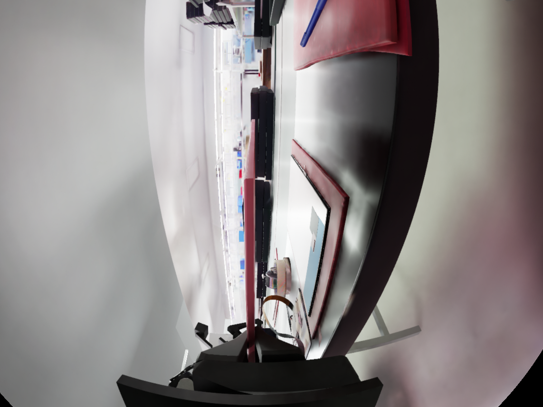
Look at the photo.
1. how much left or right till im lined up with the flat rectangular panel located at (x=297, y=320)
[centimetres]
7 right
2. Vertically, in the tool's frame, how far is it from the tool tip's line to the rectangular panel located at (x=303, y=211)? [centimetres]
9 up
3. Left of the end effector or right of it, where's the rectangular panel located at (x=303, y=211)?
right
